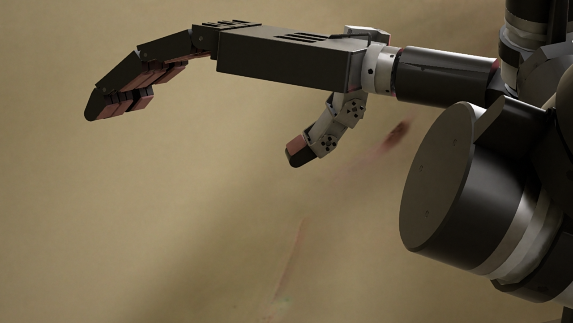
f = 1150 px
Question: What's the length of the vector from point <559, 189> to point <133, 87>? Report lengths in inches. No need to be exact. Answer in a sentence.
Answer: They're about 23 inches apart.

Question: Which is farther out, point <133, 87> or point <555, 202>? Answer in a sentence.
Answer: Point <133, 87> is more distant.

Question: Which is farther from the spot the photo was taken from, point <559, 189> or point <185, 63>? Answer in a sentence.
Answer: Point <185, 63> is further.

Question: depth of point <188, 43> relative to point <570, 211>, how much more
Report lengths in inches. No need to be exact. Tell me briefly.
Answer: Approximately 17 inches.

Question: Depth to point <331, 69>, please. Report lengths in inches. No need to be exact. Tell me briefly.
Answer: About 40 inches from the camera.

Question: Measure point <185, 63> to point <555, 202>, straight line. Report lengths in inches. No need to be exact. Tell me briefly.
Answer: About 24 inches apart.

